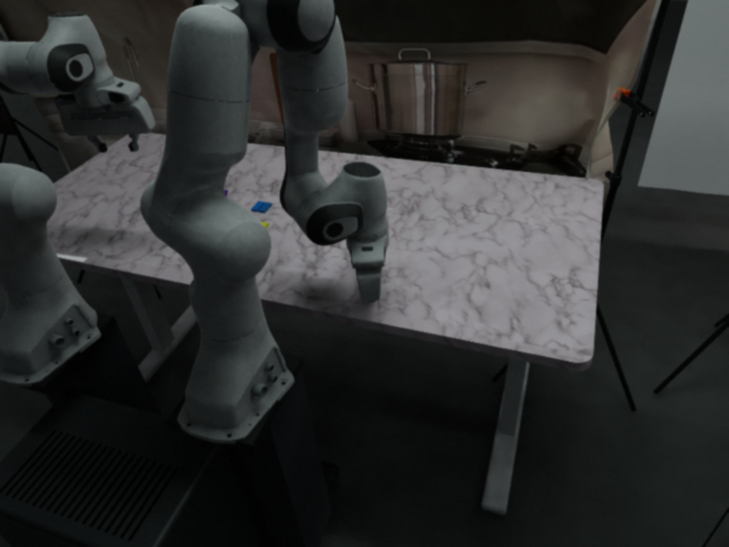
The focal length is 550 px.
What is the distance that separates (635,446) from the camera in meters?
1.70

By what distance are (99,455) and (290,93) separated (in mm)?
758

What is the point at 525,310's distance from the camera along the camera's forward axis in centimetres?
113.8

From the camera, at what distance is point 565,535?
1.51m

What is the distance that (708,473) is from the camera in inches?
63.63

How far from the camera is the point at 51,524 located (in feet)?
3.09

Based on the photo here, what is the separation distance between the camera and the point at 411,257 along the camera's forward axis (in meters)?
1.30

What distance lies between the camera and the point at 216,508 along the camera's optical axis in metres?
1.07

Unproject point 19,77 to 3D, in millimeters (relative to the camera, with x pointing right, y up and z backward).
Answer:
(-657, 373, -1050)

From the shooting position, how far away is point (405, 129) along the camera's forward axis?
1694 millimetres

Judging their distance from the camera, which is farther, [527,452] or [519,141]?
[527,452]

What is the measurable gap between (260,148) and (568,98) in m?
0.95

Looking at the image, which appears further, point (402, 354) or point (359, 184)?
point (402, 354)

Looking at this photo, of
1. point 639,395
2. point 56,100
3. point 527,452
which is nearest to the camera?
point 56,100

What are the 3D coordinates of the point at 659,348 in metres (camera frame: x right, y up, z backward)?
(1.069, -0.270, -2.000)

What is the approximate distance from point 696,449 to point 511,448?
22.04 inches

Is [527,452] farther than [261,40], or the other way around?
[527,452]

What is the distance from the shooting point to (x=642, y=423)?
69.42 inches

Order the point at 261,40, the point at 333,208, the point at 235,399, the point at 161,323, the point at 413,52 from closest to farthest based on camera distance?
the point at 261,40 < the point at 235,399 < the point at 333,208 < the point at 413,52 < the point at 161,323

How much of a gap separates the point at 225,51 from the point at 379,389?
4.747 ft

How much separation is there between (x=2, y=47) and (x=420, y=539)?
1.52 meters

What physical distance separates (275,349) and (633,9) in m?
1.07

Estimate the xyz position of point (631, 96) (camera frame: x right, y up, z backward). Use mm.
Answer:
(651, 431, -1343)
